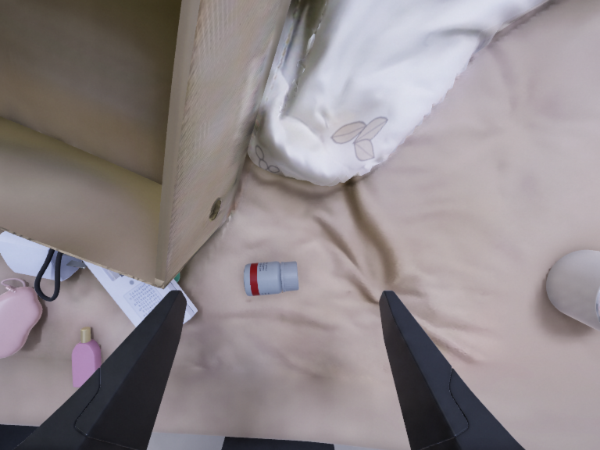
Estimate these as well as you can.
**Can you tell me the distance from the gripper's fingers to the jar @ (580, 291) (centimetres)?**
26.1 centimetres.

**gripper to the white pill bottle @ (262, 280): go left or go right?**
Left.

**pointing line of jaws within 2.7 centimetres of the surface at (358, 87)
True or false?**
False.

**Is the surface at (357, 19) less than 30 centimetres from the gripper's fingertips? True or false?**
True.

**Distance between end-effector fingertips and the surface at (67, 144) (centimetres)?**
25.6 centimetres.

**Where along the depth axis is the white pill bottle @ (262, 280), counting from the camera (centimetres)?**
22.7 centimetres.

